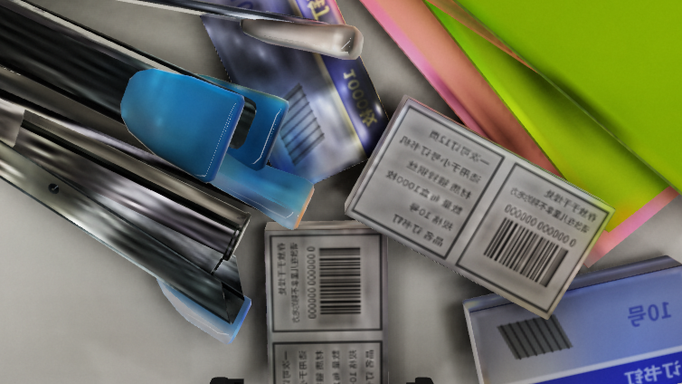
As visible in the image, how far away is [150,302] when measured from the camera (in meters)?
0.203

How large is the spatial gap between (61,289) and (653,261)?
0.476ft

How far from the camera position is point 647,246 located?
0.204 meters

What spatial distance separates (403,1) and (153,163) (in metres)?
0.066

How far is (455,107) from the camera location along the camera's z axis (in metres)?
0.189

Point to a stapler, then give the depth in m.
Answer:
(234, 122), 0.150 m

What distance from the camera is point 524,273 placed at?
0.182 meters

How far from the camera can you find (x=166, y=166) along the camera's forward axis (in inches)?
6.94

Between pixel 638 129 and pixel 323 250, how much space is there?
0.074 meters

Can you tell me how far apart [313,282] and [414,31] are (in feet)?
0.203

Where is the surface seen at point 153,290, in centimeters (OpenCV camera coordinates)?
(-4.6, 2.4, 20.2)

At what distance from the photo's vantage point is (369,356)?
0.642 feet

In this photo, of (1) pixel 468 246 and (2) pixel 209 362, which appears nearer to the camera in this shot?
(1) pixel 468 246

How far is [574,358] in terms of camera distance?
0.197 m

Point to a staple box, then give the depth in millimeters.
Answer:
(317, 339), 194 millimeters

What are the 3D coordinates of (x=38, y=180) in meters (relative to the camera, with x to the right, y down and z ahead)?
(-0.068, -0.003, 0.182)

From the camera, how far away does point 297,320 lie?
19.4cm

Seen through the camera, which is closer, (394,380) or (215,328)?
(215,328)
